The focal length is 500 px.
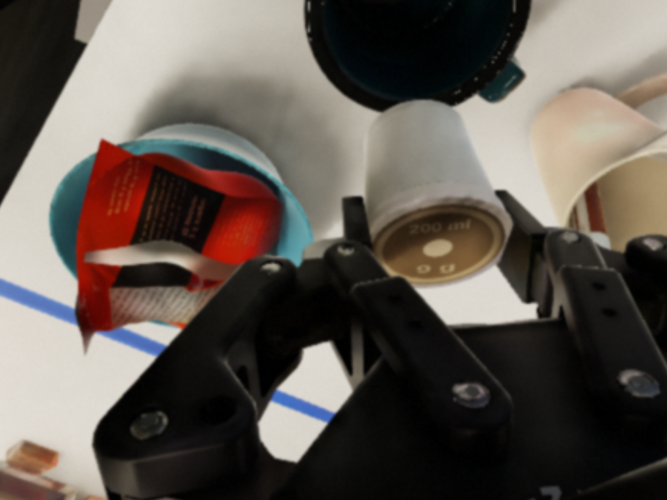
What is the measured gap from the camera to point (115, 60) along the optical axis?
321 millimetres

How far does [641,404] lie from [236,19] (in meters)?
0.303

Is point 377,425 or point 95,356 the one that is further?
point 95,356

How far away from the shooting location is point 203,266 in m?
0.318

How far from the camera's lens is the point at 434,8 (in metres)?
0.285

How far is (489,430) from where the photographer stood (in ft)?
0.236

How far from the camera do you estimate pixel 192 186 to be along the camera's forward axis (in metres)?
0.312

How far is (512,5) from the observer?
0.690 feet

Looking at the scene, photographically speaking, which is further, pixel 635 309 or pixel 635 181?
pixel 635 181

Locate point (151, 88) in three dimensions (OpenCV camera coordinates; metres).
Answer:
(-0.125, -0.112, 0.335)

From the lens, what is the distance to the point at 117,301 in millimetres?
303

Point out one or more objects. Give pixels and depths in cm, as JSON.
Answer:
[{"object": "small tapered container", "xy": [431, 187], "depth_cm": 13.8}, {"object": "small reddish-brown block", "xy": [20, 457], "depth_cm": 66.5}, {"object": "beige cup", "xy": [646, 166], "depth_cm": 32.0}, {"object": "red snack bag", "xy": [164, 238], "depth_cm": 30.5}, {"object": "dark mug", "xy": [405, 11], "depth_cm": 28.6}]

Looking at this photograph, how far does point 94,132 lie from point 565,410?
14.38 inches

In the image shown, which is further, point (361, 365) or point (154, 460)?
point (361, 365)

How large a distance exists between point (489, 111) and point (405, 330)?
0.989 ft

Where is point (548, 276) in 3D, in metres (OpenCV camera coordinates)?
(0.055, 0.006, 0.130)

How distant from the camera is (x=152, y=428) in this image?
0.080m

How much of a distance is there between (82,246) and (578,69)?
334 mm
